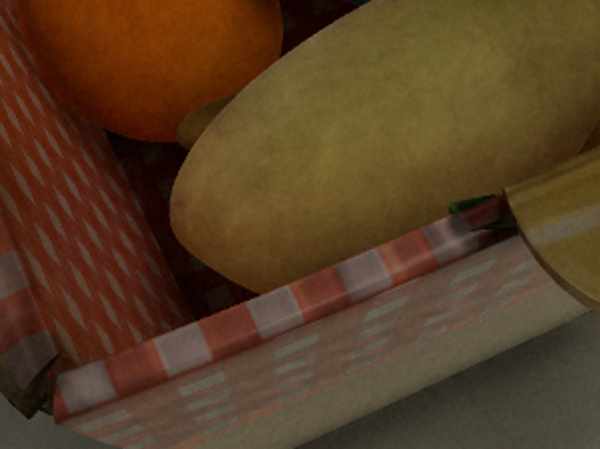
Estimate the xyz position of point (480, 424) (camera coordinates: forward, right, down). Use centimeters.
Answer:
(19.9, 3.4, 3.8)

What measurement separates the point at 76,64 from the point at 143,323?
57mm

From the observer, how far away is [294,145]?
0.499 ft

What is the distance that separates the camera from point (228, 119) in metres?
0.16

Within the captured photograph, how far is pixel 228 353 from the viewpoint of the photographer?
0.10 metres

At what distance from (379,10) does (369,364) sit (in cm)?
5.6

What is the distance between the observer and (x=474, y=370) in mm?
204

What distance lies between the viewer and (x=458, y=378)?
0.20 meters

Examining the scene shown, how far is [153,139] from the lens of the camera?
20.9 centimetres

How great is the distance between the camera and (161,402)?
0.11 metres

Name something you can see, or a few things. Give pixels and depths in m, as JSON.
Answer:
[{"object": "small orange fruit", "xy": [129, 42], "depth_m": 0.188}]

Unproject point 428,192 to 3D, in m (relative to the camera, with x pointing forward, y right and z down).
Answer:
(0.151, 0.018, -0.005)

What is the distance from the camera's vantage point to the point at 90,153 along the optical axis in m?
0.20
